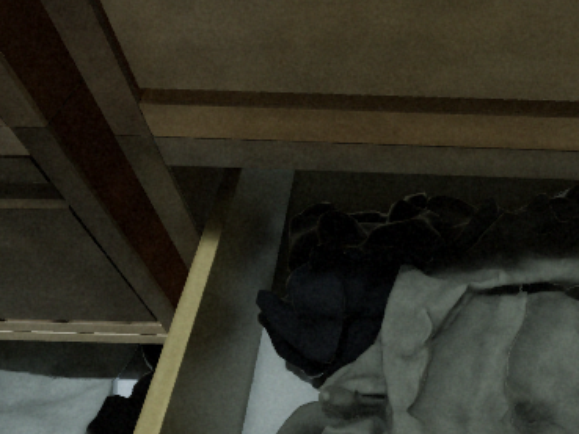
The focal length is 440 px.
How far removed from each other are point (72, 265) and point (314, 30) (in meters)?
0.28

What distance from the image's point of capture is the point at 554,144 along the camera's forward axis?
199mm

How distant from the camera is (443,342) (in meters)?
0.25

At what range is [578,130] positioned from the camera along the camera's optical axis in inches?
7.51

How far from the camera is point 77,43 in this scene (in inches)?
8.33

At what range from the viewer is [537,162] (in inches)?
8.24

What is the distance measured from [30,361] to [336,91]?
0.62m

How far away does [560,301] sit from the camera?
0.801ft

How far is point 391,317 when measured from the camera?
259 millimetres

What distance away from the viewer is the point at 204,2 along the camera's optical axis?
0.19 meters

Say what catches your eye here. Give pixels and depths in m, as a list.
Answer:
- navy cloth (344, 307): 0.272 m
- gray cloth (553, 309): 0.247 m

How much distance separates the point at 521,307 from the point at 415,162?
0.343 ft

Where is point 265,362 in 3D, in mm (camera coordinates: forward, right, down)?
(362, -12, 120)

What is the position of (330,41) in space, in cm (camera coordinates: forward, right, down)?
(18.7, 2.1, -7.3)
